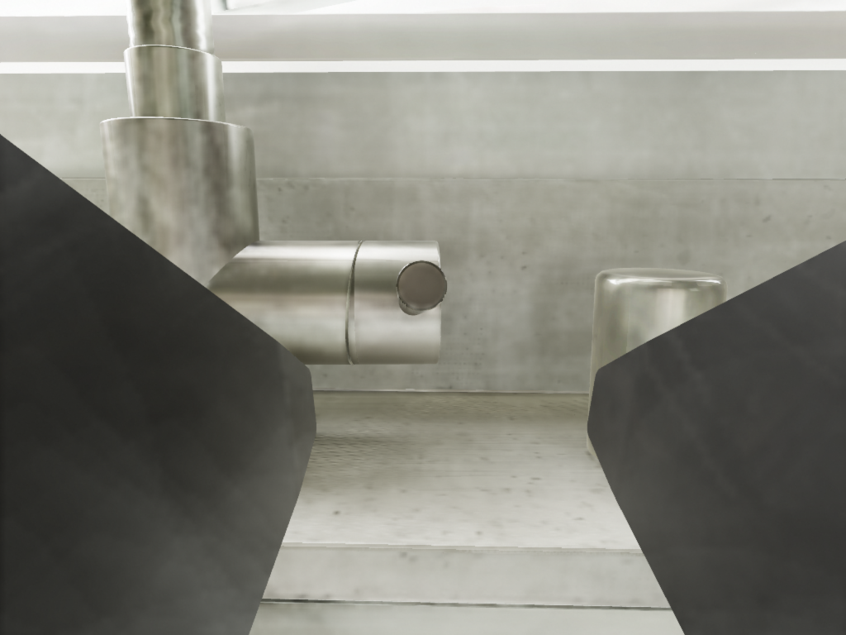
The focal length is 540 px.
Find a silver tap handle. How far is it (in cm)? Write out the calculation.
Position in the image: (389, 306)
Endpoints: (400, 240), (400, 364)
Span in pixels = 364 - 240 = 124 px
Real span ≈ 4.3 cm
Depth = focal length × real span / span in pixels = 540 × 4.3 / 124 = 18.7 cm
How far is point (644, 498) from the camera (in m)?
0.064
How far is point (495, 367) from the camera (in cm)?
26.7
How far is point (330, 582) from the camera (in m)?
0.149
